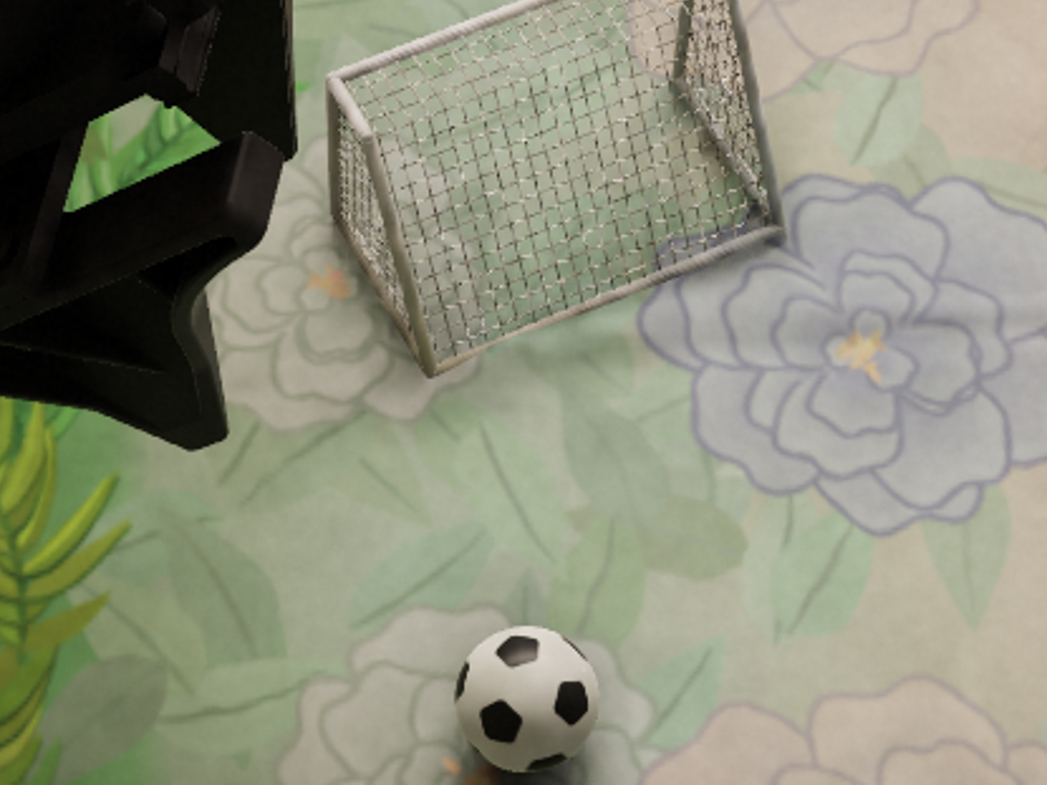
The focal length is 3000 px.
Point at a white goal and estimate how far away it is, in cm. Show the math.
Location: (420, 349)
Edges: (346, 239), (756, 75)
Span in the image = sqrt((756 - 346)^2 + (239 - 75)^2) = 442 px
True span: about 11.9 cm
Depth = focal length * true span / span in the image = 3000 * 11.9 / 442 = 80.8 cm
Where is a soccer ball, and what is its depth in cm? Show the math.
Location: (513, 682)
Edges: (526, 626), (526, 772)
Span in the image = 772 - 626 = 146 px
True span: about 3.5 cm
Depth = focal length * true span / span in the image = 3000 * 3.5 / 146 = 71.9 cm
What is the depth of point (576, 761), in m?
0.742
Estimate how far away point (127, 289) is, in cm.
59.8
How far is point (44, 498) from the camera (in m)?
0.775
